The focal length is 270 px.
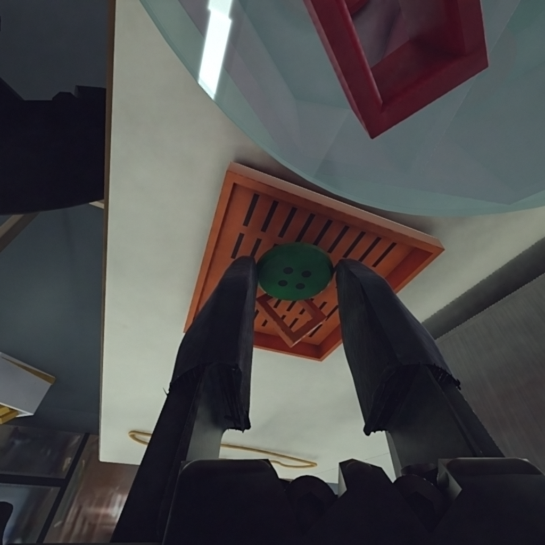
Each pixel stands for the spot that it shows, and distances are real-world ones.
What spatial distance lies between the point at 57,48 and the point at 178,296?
0.903 metres

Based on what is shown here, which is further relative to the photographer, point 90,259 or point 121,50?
point 90,259

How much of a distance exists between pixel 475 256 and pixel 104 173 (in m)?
0.311

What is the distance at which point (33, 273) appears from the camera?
1.251m

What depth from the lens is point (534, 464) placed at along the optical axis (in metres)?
0.100

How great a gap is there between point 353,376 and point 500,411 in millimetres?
85

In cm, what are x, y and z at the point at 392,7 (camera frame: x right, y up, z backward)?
(2.9, 6.5, -6.7)

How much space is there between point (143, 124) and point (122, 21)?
2.6cm

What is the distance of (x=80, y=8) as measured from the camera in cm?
62.0

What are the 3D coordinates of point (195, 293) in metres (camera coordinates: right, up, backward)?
(-0.037, -0.010, -0.131)

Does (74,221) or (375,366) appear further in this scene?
(74,221)

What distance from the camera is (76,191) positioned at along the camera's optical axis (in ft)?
0.856

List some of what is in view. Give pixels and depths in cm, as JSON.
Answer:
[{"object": "green disc", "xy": [299, 273], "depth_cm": 10.1}]

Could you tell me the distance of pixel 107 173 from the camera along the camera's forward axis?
106 mm

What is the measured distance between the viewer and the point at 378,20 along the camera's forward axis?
0.224ft

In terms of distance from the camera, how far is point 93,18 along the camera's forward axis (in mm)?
631

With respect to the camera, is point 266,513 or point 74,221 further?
point 74,221

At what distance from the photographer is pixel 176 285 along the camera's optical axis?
5.87 inches
